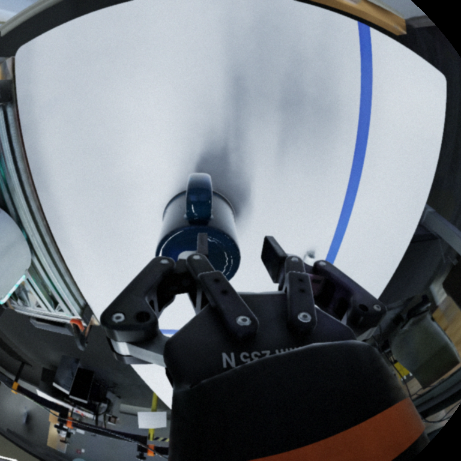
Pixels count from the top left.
Estimate how far the surface at (333, 71) sits to the left or right of the gripper tips. Reply in plain English. Answer: With respect to the gripper tips, the lateral displacement of the surface at (333, 71) is 14.3 cm to the right.
Sideways distance, fingertips to the surface at (236, 21)? Reply in plain English. Answer: The lateral shift required before the jaws line up with the surface at (236, 21) is 1.3 cm to the right.
which way in the cam pic up or down so the jaws face the surface at (333, 71)
Reply in plain English. Answer: To aim directly at the surface at (333, 71), the end effector must shift, in its own camera frame, up.
